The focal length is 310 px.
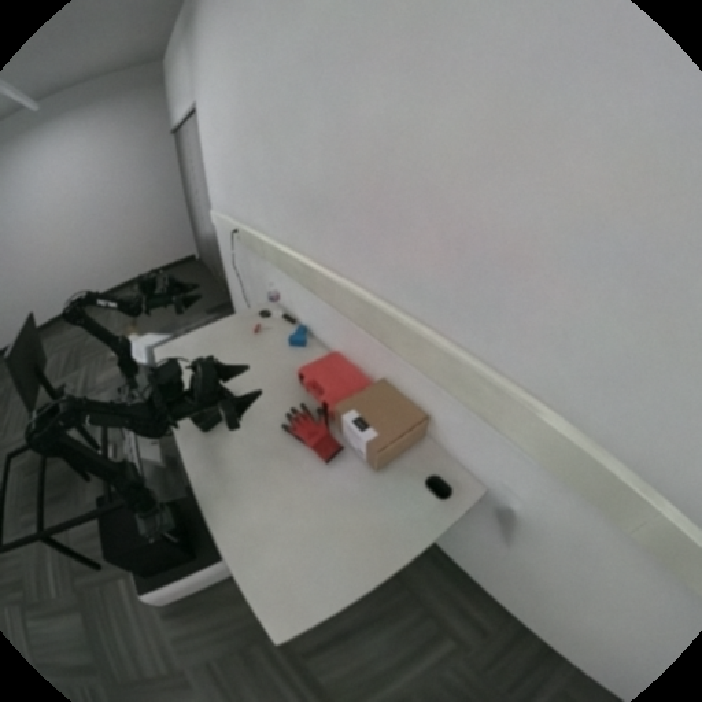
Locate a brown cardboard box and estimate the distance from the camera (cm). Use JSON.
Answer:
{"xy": [381, 410], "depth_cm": 99.6}

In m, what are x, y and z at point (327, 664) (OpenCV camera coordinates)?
(-0.108, 1.414, 0.879)

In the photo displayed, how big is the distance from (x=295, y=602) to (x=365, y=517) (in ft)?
1.070

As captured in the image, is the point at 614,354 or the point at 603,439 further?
the point at 603,439

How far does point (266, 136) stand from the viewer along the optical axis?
1088mm

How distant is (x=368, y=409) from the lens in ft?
3.288

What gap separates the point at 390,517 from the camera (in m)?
0.815

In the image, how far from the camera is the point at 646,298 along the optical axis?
1.079 ft

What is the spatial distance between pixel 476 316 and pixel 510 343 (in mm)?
103

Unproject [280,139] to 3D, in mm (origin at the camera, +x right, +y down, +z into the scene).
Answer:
(-282, -847, 1013)

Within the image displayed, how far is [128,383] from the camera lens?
38.58 inches

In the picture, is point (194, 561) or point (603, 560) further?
point (194, 561)

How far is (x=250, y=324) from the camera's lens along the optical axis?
161.5cm

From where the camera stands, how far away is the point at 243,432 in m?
1.068

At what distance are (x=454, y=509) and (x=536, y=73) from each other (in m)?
1.075

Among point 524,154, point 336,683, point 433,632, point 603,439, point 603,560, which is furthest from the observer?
point 433,632

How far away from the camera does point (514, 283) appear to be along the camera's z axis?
0.548m

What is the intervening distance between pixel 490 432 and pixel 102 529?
1505mm
